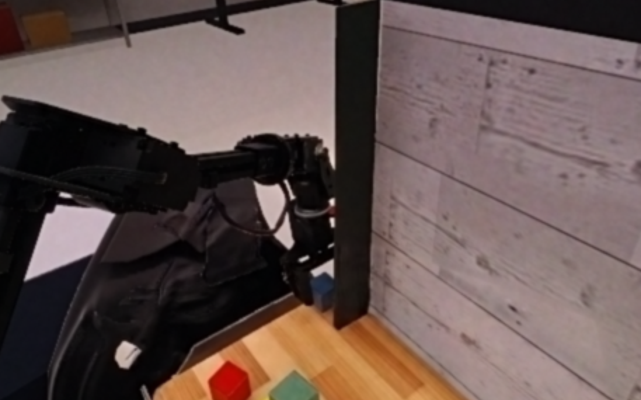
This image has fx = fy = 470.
[request] In this picture, how far from the camera is the red cube near (226,379)?
[reply] Approx. 45.5 cm.
[request] Compare the depth of the point at (23,163) and the point at (54,235). Which is farther?
[reply] The point at (54,235).
[request] I'd like the distance from the camera to the point at (114,281).
[reply] Approx. 62.5 cm.
[request] is the camera less than 9 cm away from the point at (139,170)
Return a boolean.
[reply] False
